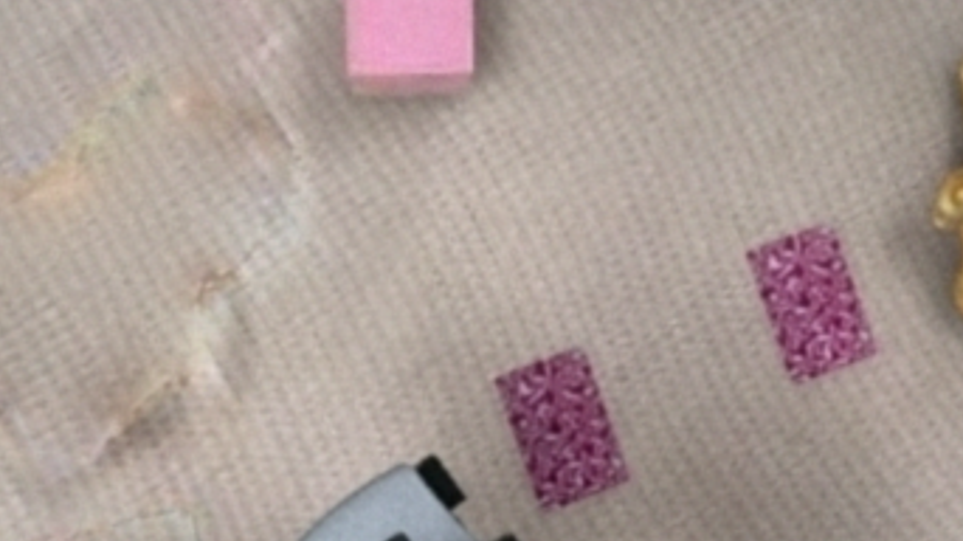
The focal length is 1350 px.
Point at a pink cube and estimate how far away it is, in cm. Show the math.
Position in the image: (387, 40)
Edge pixels: (346, 22), (473, 22)
Size in the image = 473 - 346 = 127 px
Physical size ≈ 7.0 cm
Depth = focal length × physical size / size in the image = 1350 × 7.0 / 127 = 74.4 cm
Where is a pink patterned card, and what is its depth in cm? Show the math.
Position in the image: (815, 339)
Edge pixels: (787, 236), (836, 368)
Size in the image = √((836 - 787)² + (368 - 236)²) = 141 px
Physical size ≈ 8.7 cm
Depth = focal length × physical size / size in the image = 1350 × 8.7 / 141 = 83.3 cm
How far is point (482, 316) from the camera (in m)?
0.816
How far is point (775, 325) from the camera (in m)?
0.829
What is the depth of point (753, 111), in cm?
83.3
